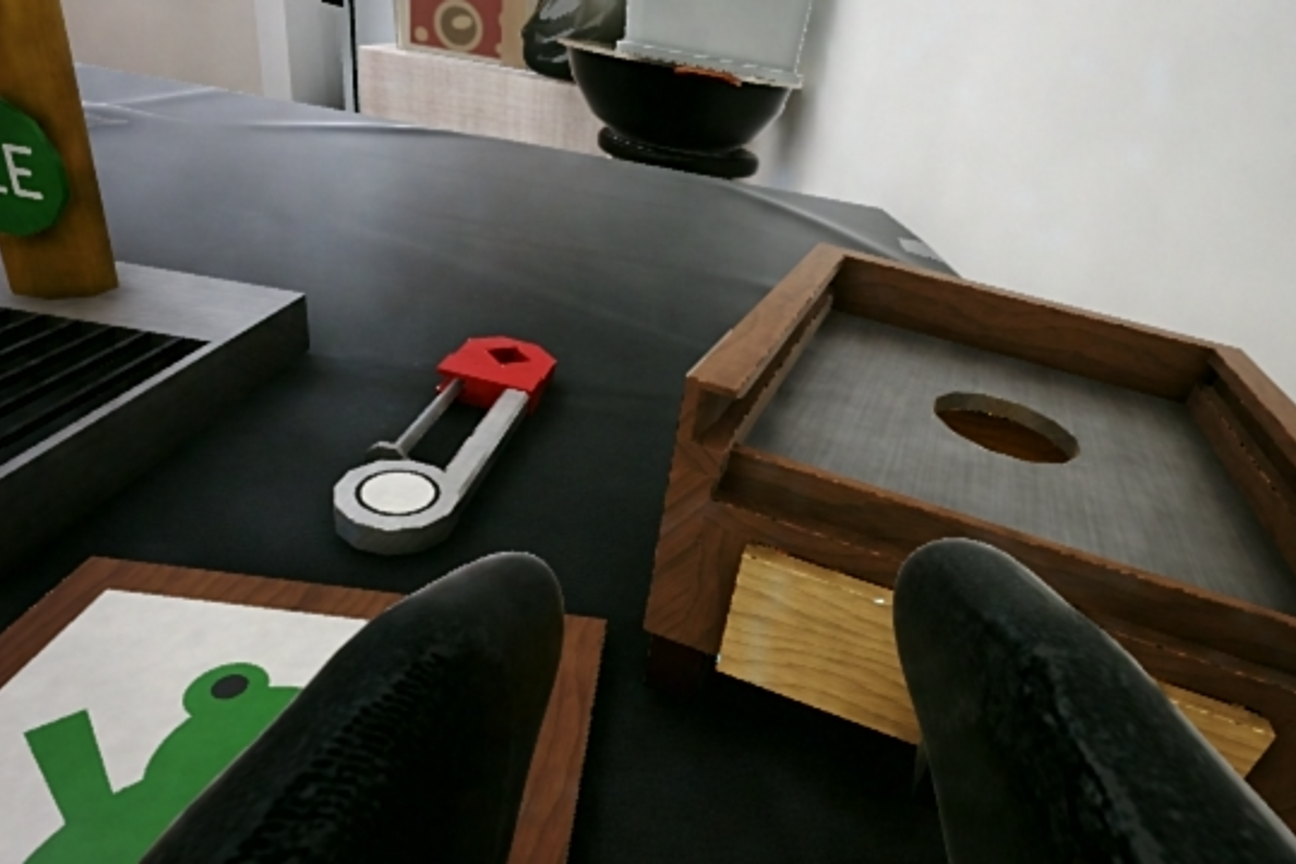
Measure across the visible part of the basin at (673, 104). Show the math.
Real size ≈ 33.7 cm
Edge pixels: (574, 81), (769, 124)
Size in pixels = sqrt((769 - 574)^2 + (124 - 81)^2) = 200 px
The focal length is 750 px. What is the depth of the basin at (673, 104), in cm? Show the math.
Depth = focal length * real size / size in pixels = 750 * 33.7 / 200 = 126.4 cm
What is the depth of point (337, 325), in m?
0.345
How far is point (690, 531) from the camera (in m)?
0.164
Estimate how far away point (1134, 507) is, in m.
0.176
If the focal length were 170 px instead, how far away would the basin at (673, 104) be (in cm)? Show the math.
Depth = focal length * real size / size in pixels = 170 * 33.7 / 200 = 28.6 cm
